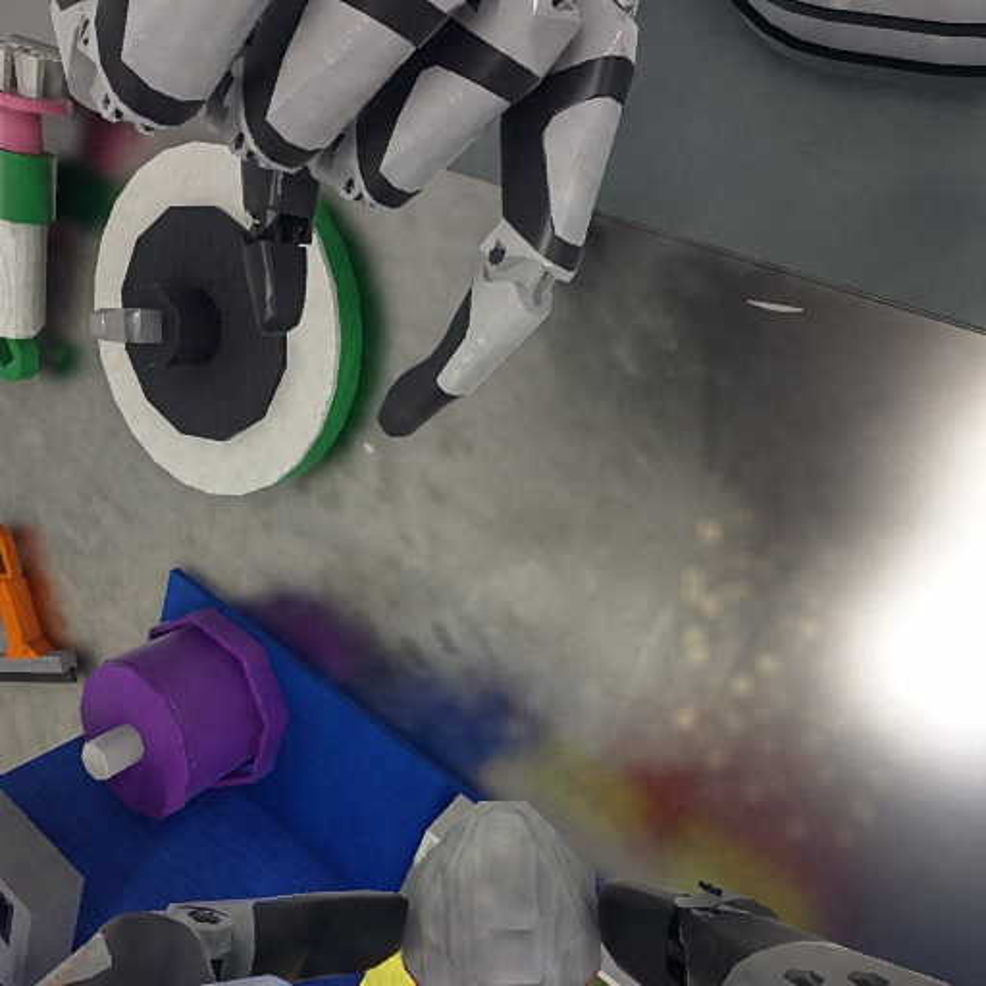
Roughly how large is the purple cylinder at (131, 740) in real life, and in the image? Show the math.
Real size ~ 7.0 cm
Edges: (94, 670), (170, 814)
Apparent size = sqrt((170 - 94)**2 + (814 - 670)**2) = 163 px
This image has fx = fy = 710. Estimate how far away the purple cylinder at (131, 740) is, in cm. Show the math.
Depth = focal length * real size / apparent size = 710 * 7.0 / 163 = 30.5 cm
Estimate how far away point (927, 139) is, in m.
0.778
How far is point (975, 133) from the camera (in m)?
0.757
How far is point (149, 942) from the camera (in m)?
0.072
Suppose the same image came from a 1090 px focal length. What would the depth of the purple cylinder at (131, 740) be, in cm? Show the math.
Depth = focal length * real size / apparent size = 1090 * 7.0 / 163 = 46.8 cm
